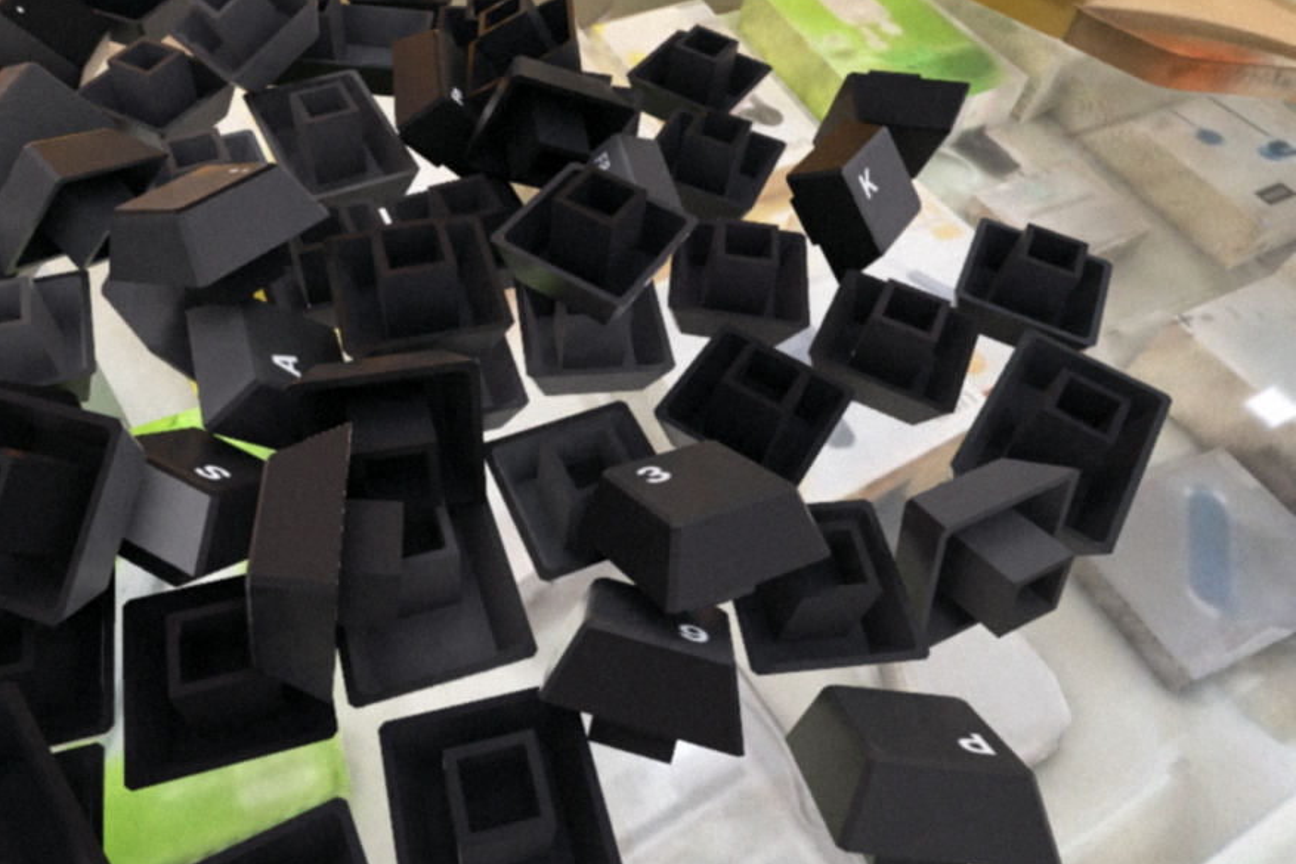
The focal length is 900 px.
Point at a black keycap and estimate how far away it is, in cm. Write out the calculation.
Pixel: (404, 303)
Edges: (334, 308), (499, 277)
Apparent size = √((499 − 334)² + (308 − 277)²) = 168 px
Physical size ≈ 1.8 cm
Distance = focal length × physical size / apparent size = 900 × 1.8 / 168 = 9.6 cm
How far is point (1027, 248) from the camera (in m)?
0.117
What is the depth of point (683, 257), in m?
0.123
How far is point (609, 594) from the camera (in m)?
0.086
